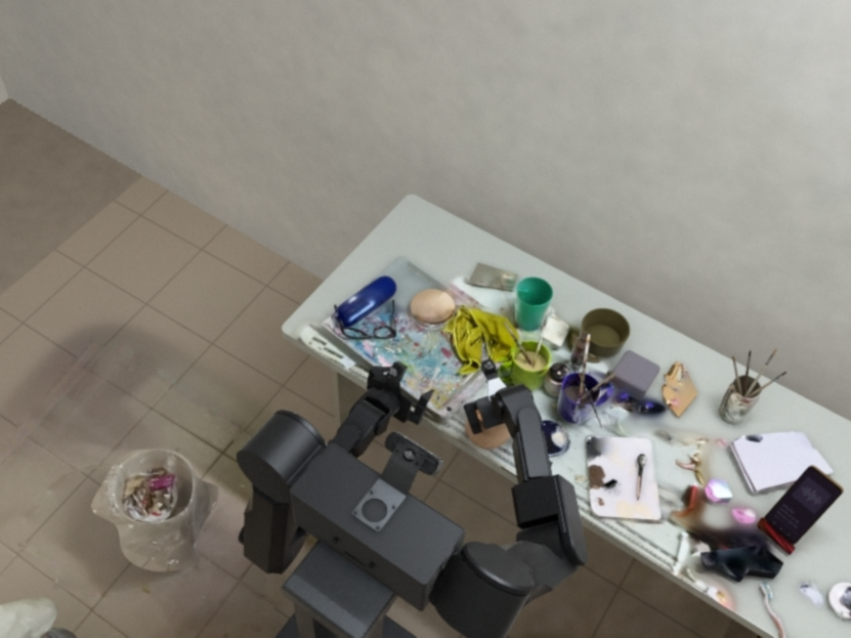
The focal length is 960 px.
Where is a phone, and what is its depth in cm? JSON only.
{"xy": [802, 502], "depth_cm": 194.0}
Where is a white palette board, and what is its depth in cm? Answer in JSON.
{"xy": [620, 455], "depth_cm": 212.4}
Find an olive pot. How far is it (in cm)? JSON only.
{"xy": [598, 327], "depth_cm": 233.0}
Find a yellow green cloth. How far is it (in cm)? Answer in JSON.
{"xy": [500, 339], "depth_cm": 226.9}
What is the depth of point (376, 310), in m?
2.37
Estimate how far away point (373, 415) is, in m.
1.98
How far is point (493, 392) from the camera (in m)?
2.04
